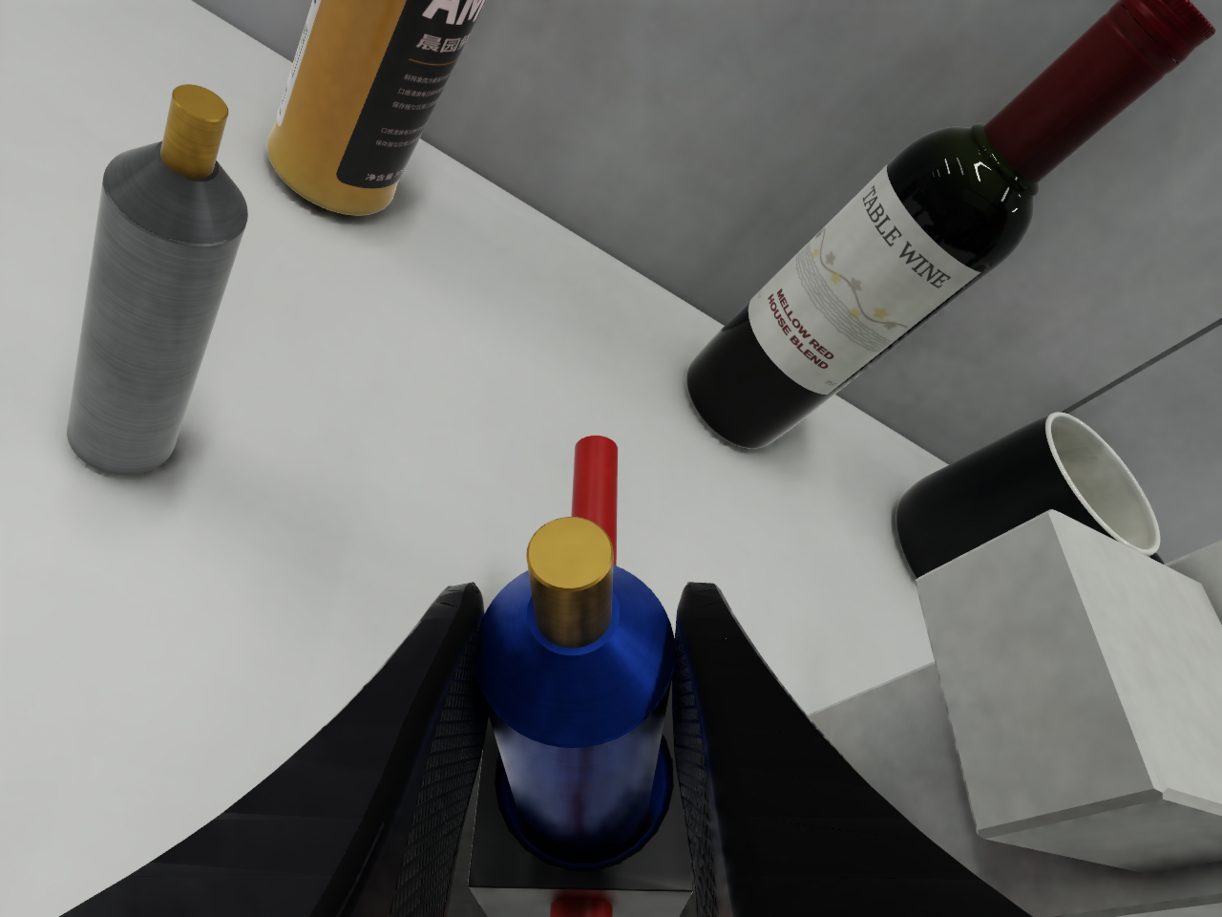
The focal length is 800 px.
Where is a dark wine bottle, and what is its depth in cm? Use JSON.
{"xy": [823, 340], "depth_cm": 34.8}
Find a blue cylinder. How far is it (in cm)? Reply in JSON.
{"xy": [612, 663], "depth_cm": 10.2}
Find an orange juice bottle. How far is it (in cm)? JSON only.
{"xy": [345, 122], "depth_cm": 30.0}
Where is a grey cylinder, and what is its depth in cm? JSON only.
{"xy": [152, 233], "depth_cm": 16.5}
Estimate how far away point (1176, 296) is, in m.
0.414
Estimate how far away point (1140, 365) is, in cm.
44.9
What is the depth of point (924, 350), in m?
0.459
